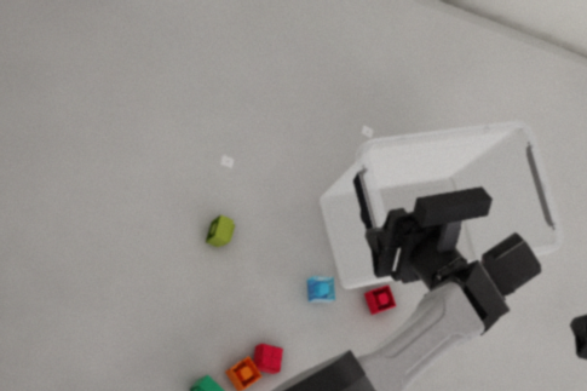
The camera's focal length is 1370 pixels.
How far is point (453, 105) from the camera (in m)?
2.080
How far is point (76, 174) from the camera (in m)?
1.743
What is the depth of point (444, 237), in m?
1.607
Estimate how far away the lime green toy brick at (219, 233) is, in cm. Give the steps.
Physical size: about 4.3 cm
Opposite edges: (215, 246), (225, 216)
Apparent size = sqrt((225 - 215)^2 + (246 - 216)^2) = 32 px
Depth = focal length * physical size / apparent size = 1370 * 4.3 / 32 = 184.1 cm
